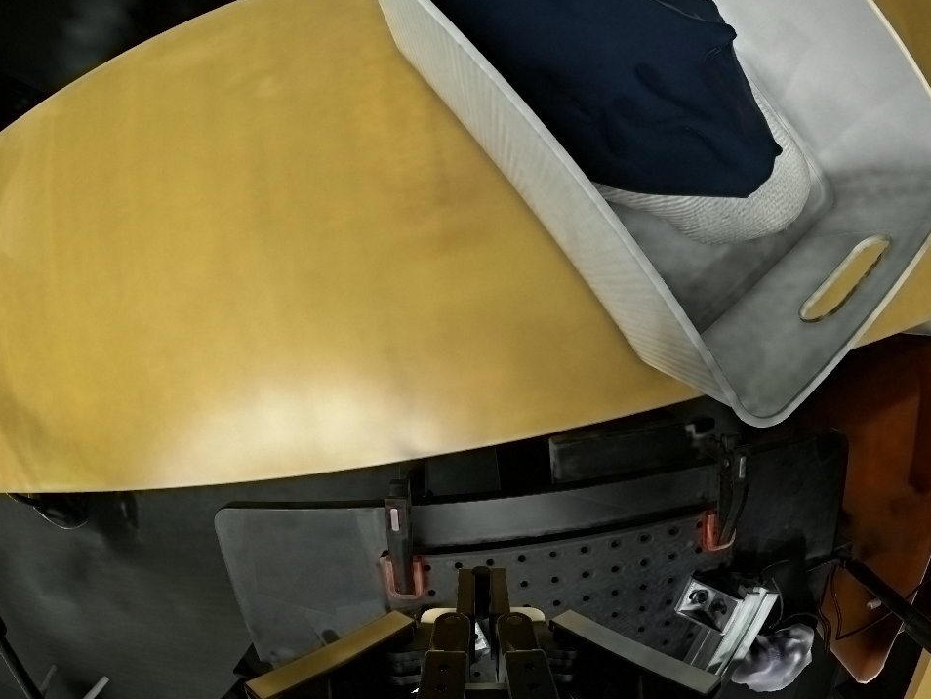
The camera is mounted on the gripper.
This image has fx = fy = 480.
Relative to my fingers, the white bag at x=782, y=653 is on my right.
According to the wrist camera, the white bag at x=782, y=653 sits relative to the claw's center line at 0.218 m down.
